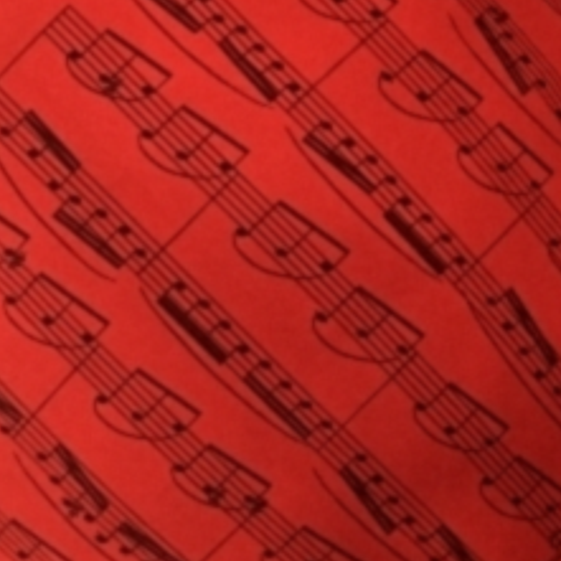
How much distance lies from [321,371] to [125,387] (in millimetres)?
40

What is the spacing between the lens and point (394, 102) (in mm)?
124

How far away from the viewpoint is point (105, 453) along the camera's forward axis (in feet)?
0.407

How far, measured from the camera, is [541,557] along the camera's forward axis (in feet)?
0.416

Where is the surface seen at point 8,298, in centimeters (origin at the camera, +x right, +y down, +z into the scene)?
(-5.6, 0.3, 12.2)

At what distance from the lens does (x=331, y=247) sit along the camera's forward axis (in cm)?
12.6

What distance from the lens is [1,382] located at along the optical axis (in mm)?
123

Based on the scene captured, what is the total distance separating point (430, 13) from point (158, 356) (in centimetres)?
9.1

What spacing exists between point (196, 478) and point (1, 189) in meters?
0.072

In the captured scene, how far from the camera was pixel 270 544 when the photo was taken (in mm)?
125

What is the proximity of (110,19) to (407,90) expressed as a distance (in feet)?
0.202

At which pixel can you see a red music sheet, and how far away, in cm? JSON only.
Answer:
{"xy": [379, 250], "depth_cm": 12.7}

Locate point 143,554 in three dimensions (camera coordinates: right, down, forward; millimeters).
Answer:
(-30, 59, 124)

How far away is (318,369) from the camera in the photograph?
126 millimetres

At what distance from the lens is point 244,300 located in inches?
4.96
